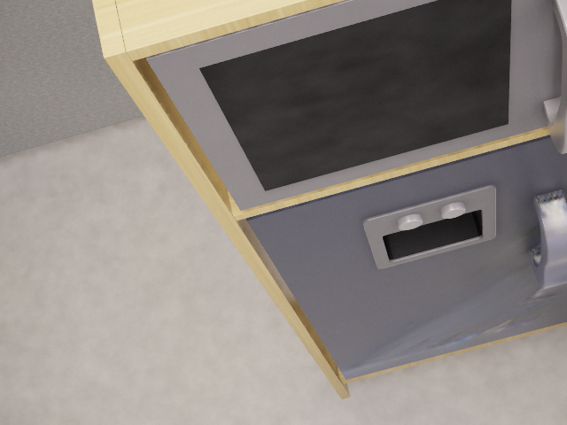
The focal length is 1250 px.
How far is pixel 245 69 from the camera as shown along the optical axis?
68.6 cm

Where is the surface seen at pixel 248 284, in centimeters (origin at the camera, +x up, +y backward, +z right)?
(-9.8, -169.7, -4.8)

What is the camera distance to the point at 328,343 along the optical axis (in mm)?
1326

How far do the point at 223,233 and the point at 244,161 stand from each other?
36.30 inches

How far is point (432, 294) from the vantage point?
1.233 meters

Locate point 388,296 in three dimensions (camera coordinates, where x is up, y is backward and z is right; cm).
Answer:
(-8.1, -120.1, 10.1)

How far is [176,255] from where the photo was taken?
1.727 metres

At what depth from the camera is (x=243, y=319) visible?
5.523 ft

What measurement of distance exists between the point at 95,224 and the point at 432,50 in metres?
1.107

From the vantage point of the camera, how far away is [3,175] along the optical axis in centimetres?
180.7

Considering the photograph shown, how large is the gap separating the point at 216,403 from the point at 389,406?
22.9 centimetres

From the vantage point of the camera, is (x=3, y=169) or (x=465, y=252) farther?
(x=3, y=169)

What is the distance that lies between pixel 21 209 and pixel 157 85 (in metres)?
1.118

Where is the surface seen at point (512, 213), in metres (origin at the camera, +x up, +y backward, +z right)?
(-0.001, -1.045, 0.192)

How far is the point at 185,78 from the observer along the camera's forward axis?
68.0 centimetres

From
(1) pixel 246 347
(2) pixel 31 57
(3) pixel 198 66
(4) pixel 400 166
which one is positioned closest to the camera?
(3) pixel 198 66

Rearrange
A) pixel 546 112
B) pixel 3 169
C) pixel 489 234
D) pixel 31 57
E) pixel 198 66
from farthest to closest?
pixel 3 169 > pixel 31 57 > pixel 489 234 > pixel 546 112 > pixel 198 66

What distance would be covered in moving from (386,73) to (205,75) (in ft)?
0.377

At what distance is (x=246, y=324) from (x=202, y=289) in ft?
0.265

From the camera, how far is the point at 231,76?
0.690 meters

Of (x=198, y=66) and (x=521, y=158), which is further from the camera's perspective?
(x=521, y=158)

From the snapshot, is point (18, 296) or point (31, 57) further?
point (18, 296)

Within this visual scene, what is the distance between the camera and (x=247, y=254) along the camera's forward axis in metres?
0.986
